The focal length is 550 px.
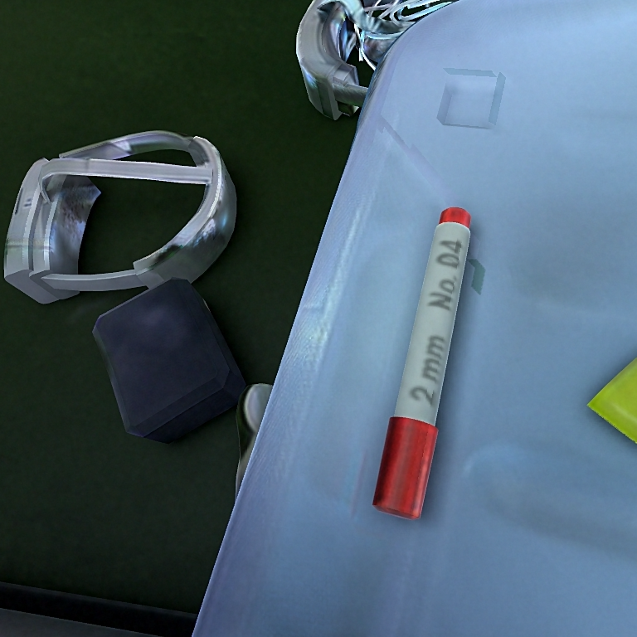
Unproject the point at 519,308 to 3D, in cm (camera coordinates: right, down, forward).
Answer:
(9.1, -0.5, 24.8)

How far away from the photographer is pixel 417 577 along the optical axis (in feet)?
0.70

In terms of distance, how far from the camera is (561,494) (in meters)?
0.21

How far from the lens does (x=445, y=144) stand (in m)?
0.29

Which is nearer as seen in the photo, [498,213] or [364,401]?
[364,401]

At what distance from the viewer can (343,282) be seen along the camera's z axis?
0.891ft

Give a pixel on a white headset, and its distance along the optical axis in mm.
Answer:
(54, 234), 674 mm

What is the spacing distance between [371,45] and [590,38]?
50.6cm

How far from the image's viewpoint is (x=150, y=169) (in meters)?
0.65

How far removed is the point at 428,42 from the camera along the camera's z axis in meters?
0.32

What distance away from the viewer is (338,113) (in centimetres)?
74.4

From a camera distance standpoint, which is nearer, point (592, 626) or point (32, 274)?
point (592, 626)

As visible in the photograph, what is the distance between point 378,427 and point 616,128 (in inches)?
7.52

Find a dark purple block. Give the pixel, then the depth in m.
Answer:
(162, 386), 0.553 m

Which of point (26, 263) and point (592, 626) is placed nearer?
point (592, 626)

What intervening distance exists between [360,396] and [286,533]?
0.07 m

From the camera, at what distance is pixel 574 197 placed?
0.27 meters

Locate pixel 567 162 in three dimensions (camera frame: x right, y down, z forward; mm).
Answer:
(124, -78, 273)

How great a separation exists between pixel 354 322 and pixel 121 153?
601 millimetres
